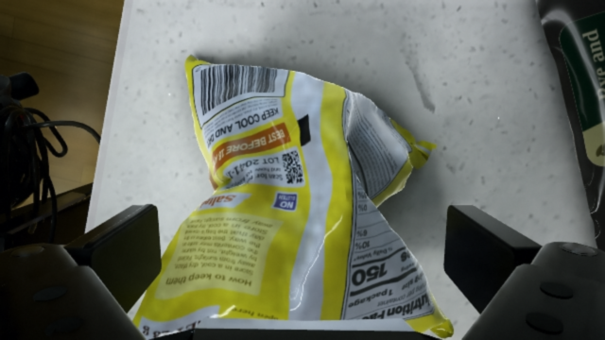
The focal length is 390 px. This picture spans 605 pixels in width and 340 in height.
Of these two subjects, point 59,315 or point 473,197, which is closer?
point 59,315

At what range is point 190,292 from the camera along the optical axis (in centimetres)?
12.7

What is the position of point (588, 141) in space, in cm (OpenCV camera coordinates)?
(14.1, -1.4, 19.1)

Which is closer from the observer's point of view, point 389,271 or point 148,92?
point 389,271

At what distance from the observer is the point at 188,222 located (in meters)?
0.144

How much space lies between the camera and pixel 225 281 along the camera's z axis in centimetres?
12.6

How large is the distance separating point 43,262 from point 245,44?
15.2 cm

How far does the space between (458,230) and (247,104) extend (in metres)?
0.092

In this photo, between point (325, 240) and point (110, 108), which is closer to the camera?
point (325, 240)

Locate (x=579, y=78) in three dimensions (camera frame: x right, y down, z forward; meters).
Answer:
(0.132, -0.044, 0.184)

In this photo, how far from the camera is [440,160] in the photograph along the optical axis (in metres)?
0.203

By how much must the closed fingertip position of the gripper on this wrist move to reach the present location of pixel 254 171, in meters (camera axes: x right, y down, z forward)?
(-0.018, -0.017, 0.016)

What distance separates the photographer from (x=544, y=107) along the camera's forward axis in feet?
0.651

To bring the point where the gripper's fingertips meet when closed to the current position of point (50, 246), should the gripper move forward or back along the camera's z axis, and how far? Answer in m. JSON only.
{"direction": "back", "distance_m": 0.057}

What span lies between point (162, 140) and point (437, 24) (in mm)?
152

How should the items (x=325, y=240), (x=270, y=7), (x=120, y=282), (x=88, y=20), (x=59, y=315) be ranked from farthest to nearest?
(x=88, y=20) > (x=270, y=7) > (x=325, y=240) > (x=120, y=282) > (x=59, y=315)

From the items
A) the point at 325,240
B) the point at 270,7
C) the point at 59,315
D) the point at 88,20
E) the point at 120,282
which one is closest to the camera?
the point at 59,315

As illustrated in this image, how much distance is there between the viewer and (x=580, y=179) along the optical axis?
204 mm

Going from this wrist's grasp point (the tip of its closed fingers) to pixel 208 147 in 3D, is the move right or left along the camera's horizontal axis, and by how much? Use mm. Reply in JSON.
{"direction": "left", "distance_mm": 40}

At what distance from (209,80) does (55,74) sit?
1.087 meters

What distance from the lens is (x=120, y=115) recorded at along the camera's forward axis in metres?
0.201

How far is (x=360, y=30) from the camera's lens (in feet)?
0.634

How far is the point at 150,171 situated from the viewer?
0.206 m

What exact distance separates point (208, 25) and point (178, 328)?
0.465 feet

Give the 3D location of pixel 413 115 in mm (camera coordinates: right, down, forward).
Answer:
(57, -28, 200)

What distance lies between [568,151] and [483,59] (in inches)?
2.62

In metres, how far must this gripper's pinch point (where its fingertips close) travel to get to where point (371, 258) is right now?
0.026
